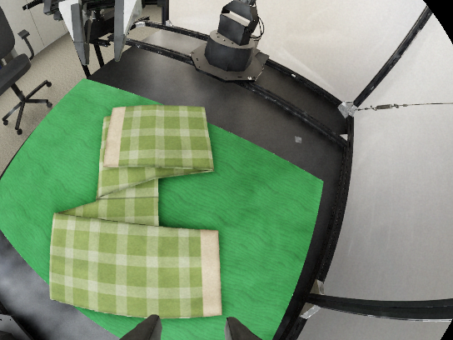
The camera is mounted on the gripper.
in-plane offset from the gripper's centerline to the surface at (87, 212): 6.2 in to the left, then 0.0 in up
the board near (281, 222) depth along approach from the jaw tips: 7.4 in
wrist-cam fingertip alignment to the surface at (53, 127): 11.2 in to the left, then 5.4 in up
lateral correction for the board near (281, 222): right
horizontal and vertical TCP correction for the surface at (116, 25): 3.5 in to the left, then 8.9 in up
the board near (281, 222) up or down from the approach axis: down
